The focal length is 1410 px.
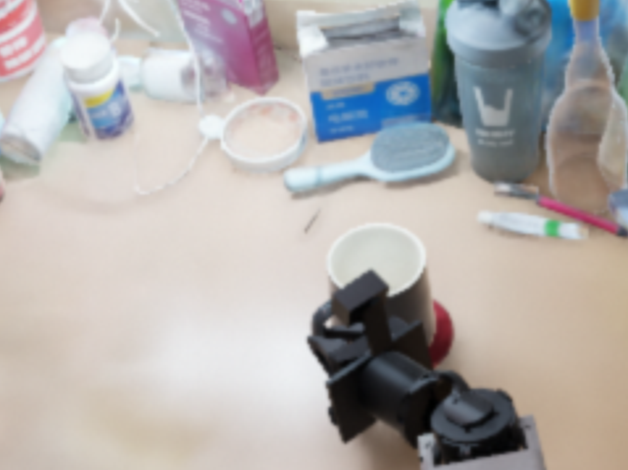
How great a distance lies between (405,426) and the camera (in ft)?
3.68

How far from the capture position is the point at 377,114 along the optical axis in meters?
1.47

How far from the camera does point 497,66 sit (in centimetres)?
128.8

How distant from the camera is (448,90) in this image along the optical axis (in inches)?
58.28

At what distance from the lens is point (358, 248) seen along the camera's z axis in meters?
1.29

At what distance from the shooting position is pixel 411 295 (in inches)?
48.52

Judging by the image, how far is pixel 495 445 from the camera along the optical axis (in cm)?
106.6
